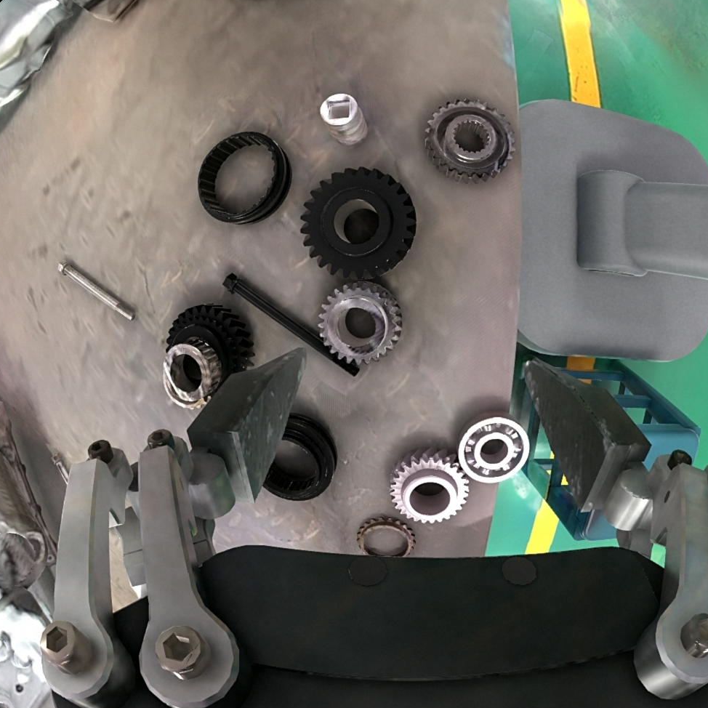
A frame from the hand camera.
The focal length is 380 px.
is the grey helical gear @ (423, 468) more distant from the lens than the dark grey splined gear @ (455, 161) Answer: yes
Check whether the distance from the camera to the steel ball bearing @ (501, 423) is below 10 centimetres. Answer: no
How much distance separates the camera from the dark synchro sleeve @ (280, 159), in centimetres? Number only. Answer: 22.3
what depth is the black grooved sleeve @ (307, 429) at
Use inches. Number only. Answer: 10.1
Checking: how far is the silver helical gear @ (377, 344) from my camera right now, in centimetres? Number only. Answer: 22.5
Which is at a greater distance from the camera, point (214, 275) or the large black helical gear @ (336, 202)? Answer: point (214, 275)
